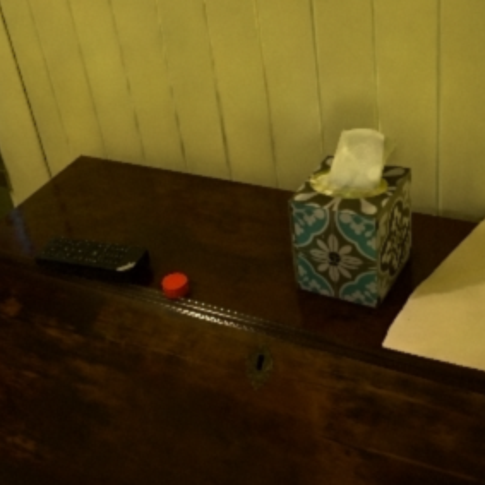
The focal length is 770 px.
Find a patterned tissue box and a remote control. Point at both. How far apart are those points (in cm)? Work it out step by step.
Patterned tissue box: at (329, 249), depth ≈ 89.3 cm
Remote control: at (89, 252), depth ≈ 104.9 cm
Offset across the image ≈ 30.9 cm
Depth offset = 104.9 − 89.3 = 15.6 cm
Straight-line distance = √(offset across the image² + depth offset²) = √(30.9² + 15.6²) = 34.6 cm
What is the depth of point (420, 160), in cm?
104.2
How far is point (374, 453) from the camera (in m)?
0.82
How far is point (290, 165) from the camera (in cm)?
115.6
